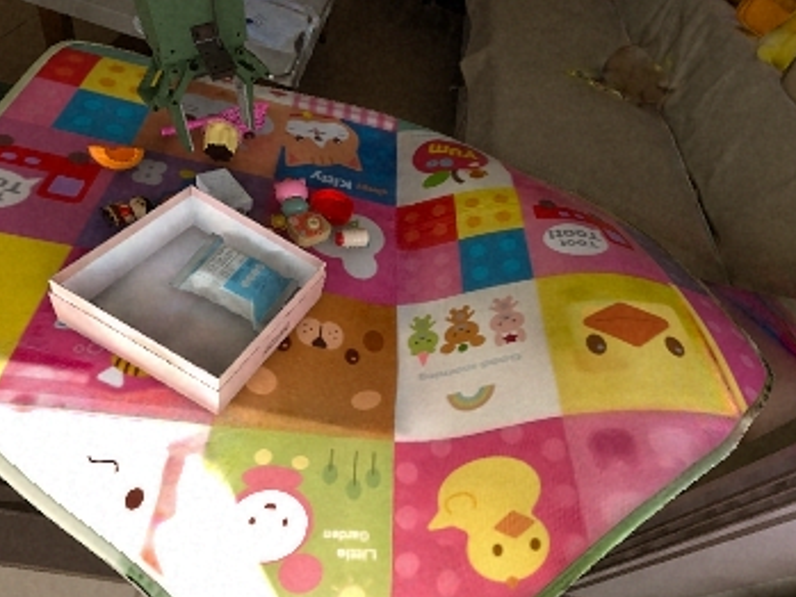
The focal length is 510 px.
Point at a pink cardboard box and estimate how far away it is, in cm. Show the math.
Location: (124, 311)
Edge pixels: (107, 241), (279, 344)
Size in the image = sqrt((279 - 107)^2 + (344 - 241)^2) = 200 px
Actual size ≈ 21.2 cm
Distance from the camera = focal length * actual size / size in the image = 510 * 21.2 / 200 = 54.1 cm
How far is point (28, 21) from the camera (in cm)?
160.5
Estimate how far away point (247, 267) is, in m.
0.61
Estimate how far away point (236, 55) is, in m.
0.57
